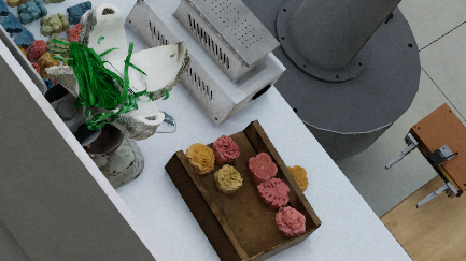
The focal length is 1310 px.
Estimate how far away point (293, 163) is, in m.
2.41
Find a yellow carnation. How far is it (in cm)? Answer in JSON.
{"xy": [222, 179], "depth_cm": 226.7}
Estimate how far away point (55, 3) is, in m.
2.37
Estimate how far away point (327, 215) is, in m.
2.39
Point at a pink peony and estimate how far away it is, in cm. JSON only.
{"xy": [294, 219], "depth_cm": 228.3}
